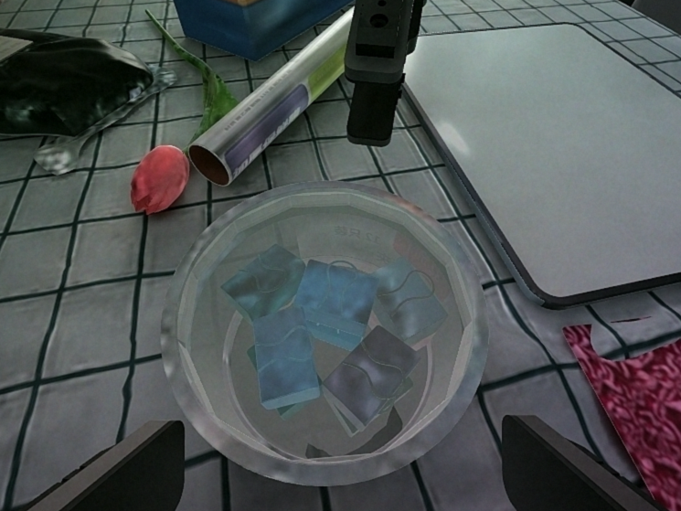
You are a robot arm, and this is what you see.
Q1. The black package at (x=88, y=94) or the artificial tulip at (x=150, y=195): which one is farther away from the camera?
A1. black package

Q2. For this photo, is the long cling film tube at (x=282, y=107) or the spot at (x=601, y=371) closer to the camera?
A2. spot at (x=601, y=371)

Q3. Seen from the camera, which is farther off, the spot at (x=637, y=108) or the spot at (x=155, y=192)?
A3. spot at (x=637, y=108)

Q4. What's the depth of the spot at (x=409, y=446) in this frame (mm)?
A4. 82

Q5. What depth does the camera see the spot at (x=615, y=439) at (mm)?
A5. 140

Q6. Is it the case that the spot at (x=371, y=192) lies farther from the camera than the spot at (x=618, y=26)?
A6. no

